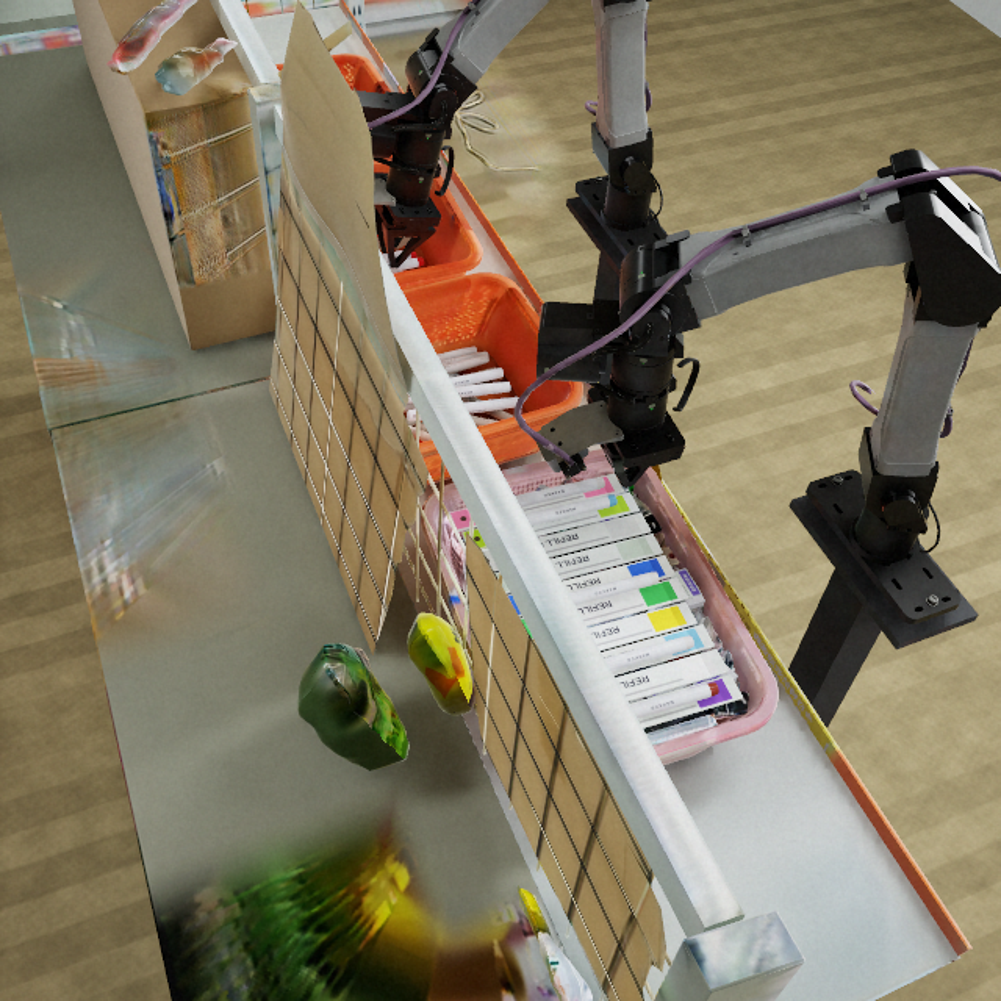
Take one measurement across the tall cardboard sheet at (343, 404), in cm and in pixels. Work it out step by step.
True size ≈ 52.1 cm
Edge pixels: (284, 55), (381, 625)
Apparent size = √((381 − 284)² + (625 − 55)²) = 578 px
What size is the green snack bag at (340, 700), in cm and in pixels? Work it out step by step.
True size ≈ 11.9 cm
Edge pixels: (315, 655), (379, 769)
Apparent size = √((379 − 315)² + (769 − 655)²) = 131 px
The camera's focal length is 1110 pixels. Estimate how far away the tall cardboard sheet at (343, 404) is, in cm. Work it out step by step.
Distance = focal length × true size ÷ apparent size = 1110 × 52.1 ÷ 578 = 100.1 cm
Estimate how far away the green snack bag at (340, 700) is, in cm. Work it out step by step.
Distance = focal length × true size ÷ apparent size = 1110 × 11.9 ÷ 131 = 100.8 cm
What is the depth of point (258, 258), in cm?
133.5
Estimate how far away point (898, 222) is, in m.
0.873
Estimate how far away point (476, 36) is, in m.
1.275
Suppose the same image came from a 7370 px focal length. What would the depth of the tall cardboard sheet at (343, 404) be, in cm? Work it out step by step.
Distance = focal length × true size ÷ apparent size = 7370 × 52.1 ÷ 578 = 664.3 cm
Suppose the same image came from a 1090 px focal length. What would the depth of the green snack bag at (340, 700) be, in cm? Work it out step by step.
Distance = focal length × true size ÷ apparent size = 1090 × 11.9 ÷ 131 = 99.0 cm
